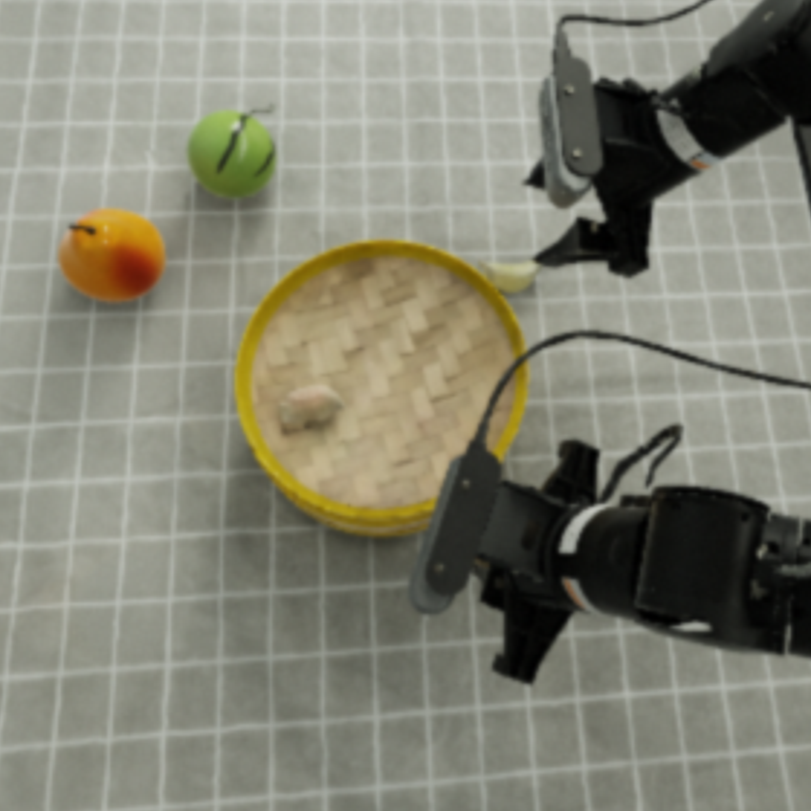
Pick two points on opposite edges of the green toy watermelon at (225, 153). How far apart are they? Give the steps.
Physical size: about 7.3 cm
Opposite edges: (185, 156), (274, 150)
Size in the image = sqrt((274 - 185)^2 + (156 - 150)^2) = 89 px
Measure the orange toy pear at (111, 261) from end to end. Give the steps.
Physical size: about 7.4 cm
Opposite edges: (111, 209), (111, 301)
Size in the image = 301 - 209 = 92 px
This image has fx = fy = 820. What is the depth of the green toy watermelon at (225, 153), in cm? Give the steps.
Distance = focal length * physical size / size in the image = 820 * 7.3 / 89 = 67.3 cm
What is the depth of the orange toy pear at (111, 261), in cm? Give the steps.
Distance = focal length * physical size / size in the image = 820 * 7.4 / 92 = 66.0 cm
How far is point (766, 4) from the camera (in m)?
0.454
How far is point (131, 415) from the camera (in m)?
0.669
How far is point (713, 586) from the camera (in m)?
0.334
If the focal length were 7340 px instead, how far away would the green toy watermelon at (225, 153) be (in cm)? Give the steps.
Distance = focal length * physical size / size in the image = 7340 * 7.3 / 89 = 602.0 cm
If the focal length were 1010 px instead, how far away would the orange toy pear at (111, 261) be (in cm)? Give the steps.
Distance = focal length * physical size / size in the image = 1010 * 7.4 / 92 = 81.2 cm
